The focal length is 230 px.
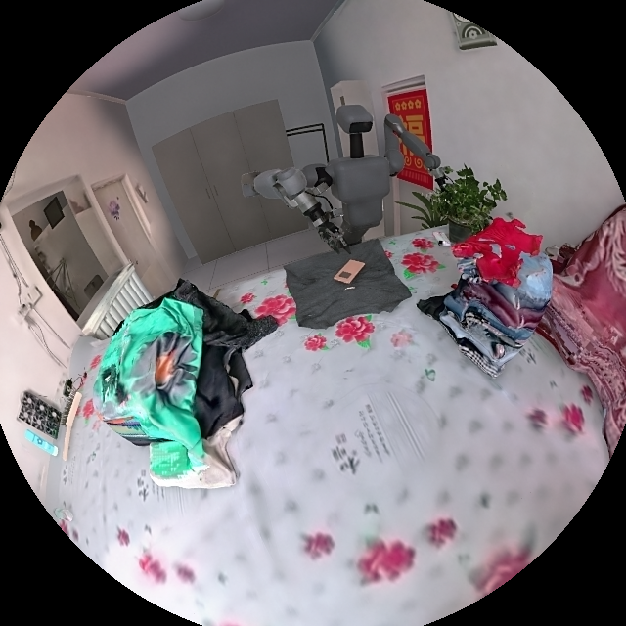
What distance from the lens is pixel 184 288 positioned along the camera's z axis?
79.2 cm

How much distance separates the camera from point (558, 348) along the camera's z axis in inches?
18.35

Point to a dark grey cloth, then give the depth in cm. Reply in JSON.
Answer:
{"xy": [335, 304], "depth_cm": 88.2}

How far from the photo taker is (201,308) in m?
0.795

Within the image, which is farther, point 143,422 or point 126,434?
point 126,434

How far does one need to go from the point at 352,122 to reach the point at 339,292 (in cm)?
78.2

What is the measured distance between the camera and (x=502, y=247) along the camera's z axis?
445 mm

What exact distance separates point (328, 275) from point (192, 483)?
946mm

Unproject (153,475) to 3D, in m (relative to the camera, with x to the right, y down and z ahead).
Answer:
(-0.481, 0.490, 0.443)

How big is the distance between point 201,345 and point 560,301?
4.014 feet

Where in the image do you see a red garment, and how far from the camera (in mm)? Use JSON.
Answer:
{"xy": [490, 264], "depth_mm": 419}

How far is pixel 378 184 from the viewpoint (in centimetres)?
101.0

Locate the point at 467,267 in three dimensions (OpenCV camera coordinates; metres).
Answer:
(0.369, -0.109, 0.454)

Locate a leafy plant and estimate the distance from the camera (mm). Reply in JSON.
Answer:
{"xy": [460, 208], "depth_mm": 877}

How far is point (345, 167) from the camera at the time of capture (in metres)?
0.925

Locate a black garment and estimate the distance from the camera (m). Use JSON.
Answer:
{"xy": [220, 329], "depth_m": 0.809}

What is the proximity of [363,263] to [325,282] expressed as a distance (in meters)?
0.196

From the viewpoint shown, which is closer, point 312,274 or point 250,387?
point 250,387

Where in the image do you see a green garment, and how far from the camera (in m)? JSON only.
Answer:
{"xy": [141, 380], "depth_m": 0.501}

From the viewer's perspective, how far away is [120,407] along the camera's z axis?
0.443 metres

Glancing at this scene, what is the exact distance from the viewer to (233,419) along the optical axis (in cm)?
59.7

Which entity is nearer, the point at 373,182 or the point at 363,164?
the point at 363,164
